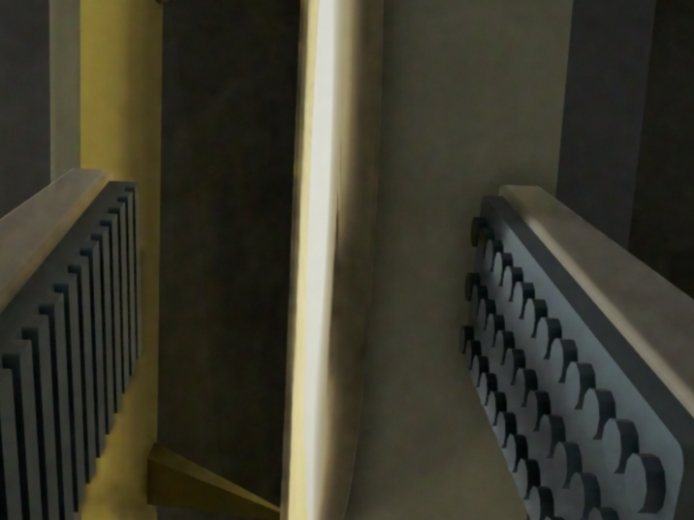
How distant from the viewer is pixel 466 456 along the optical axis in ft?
0.395

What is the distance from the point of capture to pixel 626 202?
0.201m

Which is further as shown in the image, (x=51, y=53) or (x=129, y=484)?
(x=129, y=484)

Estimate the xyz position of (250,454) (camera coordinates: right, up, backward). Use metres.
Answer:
(-0.102, -0.206, -0.980)

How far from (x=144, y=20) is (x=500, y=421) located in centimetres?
61.9

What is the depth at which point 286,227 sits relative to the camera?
978 millimetres

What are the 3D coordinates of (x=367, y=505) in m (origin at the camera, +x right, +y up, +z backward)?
(0.003, -0.032, -0.120)

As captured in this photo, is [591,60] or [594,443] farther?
[591,60]

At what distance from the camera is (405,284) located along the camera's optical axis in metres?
0.117

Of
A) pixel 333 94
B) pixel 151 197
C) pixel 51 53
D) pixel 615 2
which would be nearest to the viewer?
pixel 333 94

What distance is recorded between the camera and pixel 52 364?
63mm

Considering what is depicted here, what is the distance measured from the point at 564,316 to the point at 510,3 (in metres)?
0.056

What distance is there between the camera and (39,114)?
2.411 ft

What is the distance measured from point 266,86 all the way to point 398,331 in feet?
2.804

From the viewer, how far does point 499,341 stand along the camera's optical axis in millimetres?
84

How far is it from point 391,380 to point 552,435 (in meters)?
0.052

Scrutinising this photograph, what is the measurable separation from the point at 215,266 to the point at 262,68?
0.208 m

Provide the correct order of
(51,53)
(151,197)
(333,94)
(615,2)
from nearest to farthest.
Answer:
(333,94) < (615,2) < (51,53) < (151,197)

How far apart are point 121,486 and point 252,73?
1.558 ft

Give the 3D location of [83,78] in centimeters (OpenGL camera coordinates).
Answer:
(-13.1, 9.0, -46.3)

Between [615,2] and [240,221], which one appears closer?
[615,2]

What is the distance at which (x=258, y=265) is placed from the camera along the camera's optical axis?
97.8 centimetres

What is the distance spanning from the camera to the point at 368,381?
0.118m
